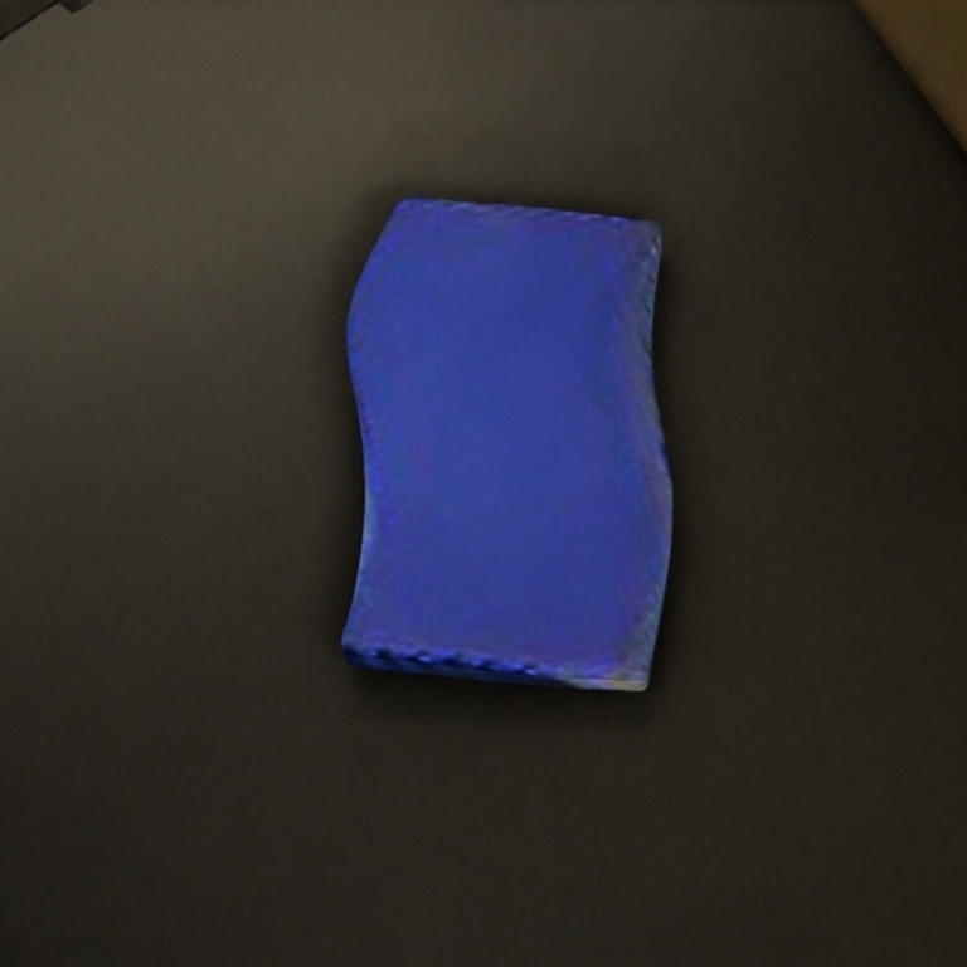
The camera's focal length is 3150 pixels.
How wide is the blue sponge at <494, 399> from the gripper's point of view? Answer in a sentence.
The blue sponge at <494, 399> measures 71 mm across.
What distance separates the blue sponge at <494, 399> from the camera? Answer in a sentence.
The picture puts the blue sponge at <494, 399> at a depth of 741 mm.
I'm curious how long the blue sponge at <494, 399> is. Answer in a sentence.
The object referred to as the blue sponge at <494, 399> is roughly 117 mm long.
